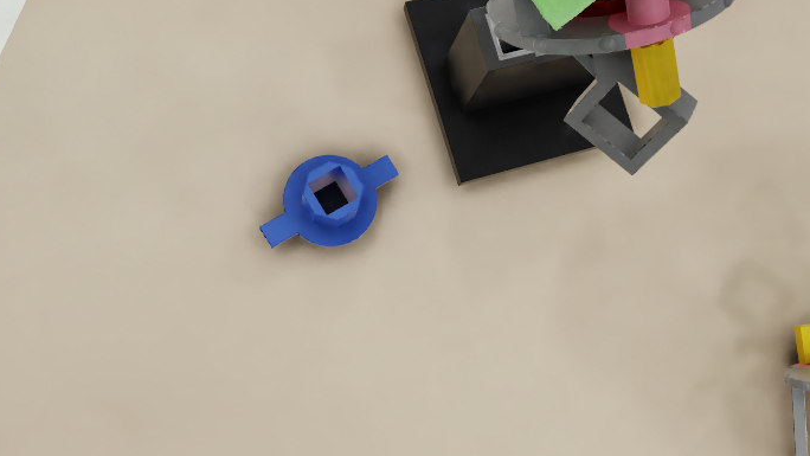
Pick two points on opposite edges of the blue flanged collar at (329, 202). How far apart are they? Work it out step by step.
True size ≈ 3.9 cm
Endpoints: (328, 155), (330, 247)
Apparent size = √((330 − 328)² + (247 − 155)²) = 92 px
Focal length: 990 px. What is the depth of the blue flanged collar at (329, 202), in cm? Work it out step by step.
Distance = focal length × true size ÷ apparent size = 990 × 3.9 ÷ 92 = 42.0 cm
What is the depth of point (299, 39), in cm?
43.3
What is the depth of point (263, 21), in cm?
43.1
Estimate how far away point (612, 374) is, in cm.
44.1
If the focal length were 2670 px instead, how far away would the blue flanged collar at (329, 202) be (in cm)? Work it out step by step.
Distance = focal length × true size ÷ apparent size = 2670 × 3.9 ÷ 92 = 113.2 cm
